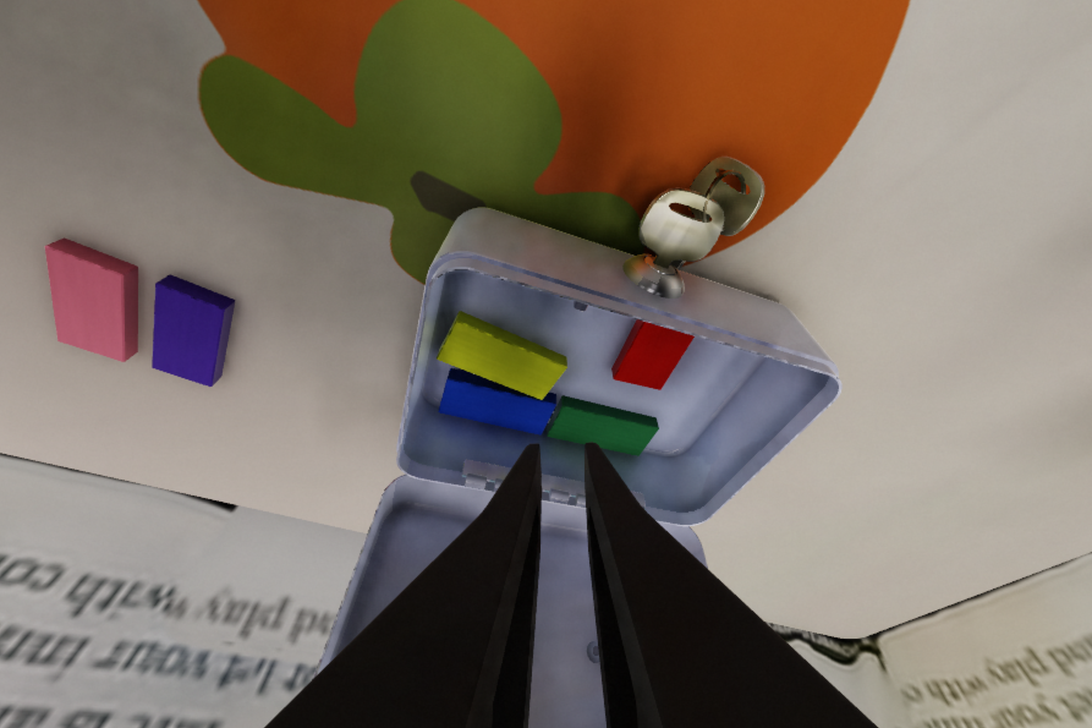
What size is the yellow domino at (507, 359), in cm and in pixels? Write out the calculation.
Physical size ≈ 4.5 cm
Opposite edges: (447, 334), (557, 381)
Apparent size = sqrt((557 - 447)^2 + (381 - 334)^2) = 120 px
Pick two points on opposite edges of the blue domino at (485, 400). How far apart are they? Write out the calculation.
Physical size ≈ 4.4 cm
Opposite edges: (444, 390), (550, 416)
Apparent size = sqrt((550 - 444)^2 + (416 - 390)^2) = 109 px
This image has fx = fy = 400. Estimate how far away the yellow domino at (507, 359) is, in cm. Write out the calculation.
Depth = focal length * physical size / apparent size = 400 * 4.5 / 120 = 15.0 cm
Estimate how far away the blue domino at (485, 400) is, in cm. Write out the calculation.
Depth = focal length * physical size / apparent size = 400 * 4.4 / 109 = 16.1 cm
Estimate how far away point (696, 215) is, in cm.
12.2
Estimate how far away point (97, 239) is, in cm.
13.1
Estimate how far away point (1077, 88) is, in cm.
11.1
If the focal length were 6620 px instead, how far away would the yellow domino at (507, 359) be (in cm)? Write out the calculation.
Depth = focal length * physical size / apparent size = 6620 * 4.5 / 120 = 248.2 cm
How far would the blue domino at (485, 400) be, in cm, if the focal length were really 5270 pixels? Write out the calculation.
Depth = focal length * physical size / apparent size = 5270 * 4.4 / 109 = 212.7 cm
